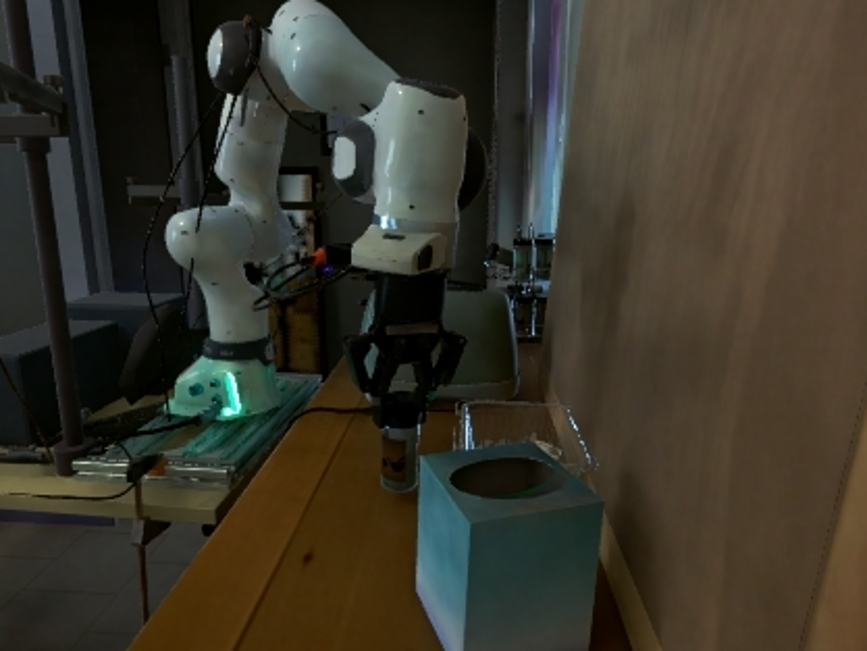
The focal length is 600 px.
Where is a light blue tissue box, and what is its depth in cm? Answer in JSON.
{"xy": [510, 566], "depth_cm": 42.7}
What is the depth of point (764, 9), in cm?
34.5
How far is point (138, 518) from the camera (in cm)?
91.8
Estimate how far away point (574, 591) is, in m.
0.45
